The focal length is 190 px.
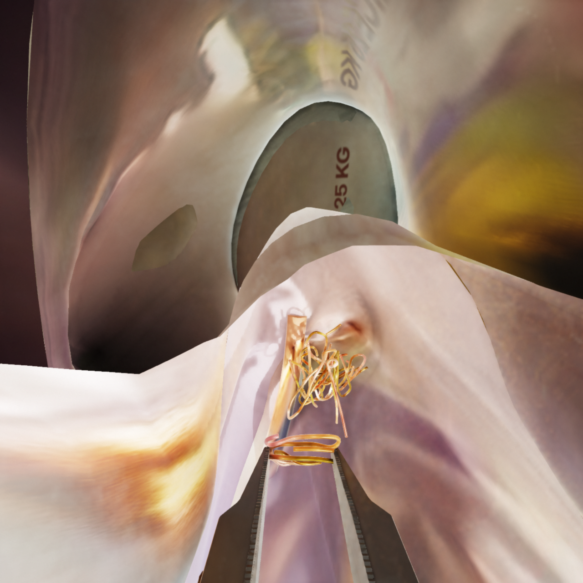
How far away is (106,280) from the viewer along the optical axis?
4.43 inches

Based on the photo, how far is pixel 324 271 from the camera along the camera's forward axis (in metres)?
0.166

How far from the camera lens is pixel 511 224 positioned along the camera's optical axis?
0.268ft

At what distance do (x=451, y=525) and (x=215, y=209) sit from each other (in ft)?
0.933

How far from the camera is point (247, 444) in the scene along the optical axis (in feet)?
0.584

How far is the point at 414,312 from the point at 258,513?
8.9 centimetres

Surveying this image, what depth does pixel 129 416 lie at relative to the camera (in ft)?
0.069

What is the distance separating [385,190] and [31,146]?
12.55 inches

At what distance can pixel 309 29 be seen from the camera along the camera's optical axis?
0.320 ft

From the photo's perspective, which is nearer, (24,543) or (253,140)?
(24,543)

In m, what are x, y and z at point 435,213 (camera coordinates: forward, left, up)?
(0.130, -0.100, 0.054)

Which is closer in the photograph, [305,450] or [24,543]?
[24,543]

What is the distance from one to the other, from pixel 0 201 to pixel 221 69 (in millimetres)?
90

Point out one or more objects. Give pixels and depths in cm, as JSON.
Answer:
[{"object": "bent copper wire", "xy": [307, 446], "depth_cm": 8.9}]

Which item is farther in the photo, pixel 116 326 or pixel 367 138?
pixel 367 138

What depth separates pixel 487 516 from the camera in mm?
77

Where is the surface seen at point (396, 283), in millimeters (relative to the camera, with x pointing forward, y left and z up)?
(68, -38, 3)

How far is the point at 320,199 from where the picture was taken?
274 millimetres
